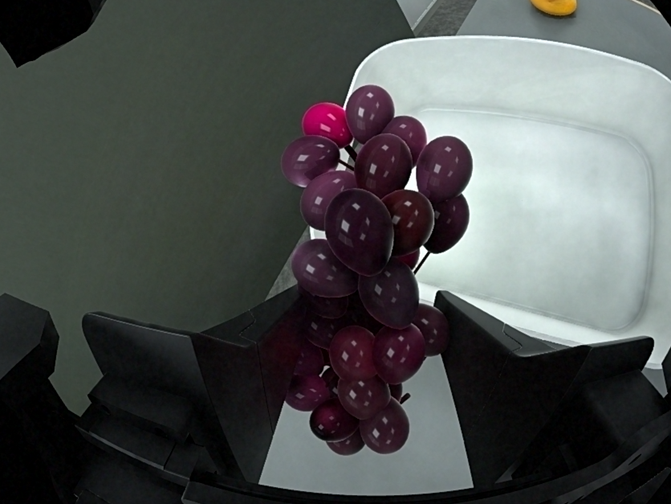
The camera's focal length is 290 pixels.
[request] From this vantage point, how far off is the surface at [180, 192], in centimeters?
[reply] 80.3 cm
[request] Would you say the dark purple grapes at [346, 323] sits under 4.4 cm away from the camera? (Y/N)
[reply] N
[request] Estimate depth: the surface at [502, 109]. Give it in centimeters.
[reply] 22.5 cm
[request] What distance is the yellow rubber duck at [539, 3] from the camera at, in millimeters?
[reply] 191 mm
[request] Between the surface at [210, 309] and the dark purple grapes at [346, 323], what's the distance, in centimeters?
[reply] 121.1 cm
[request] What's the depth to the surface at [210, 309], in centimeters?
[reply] 115.4 cm
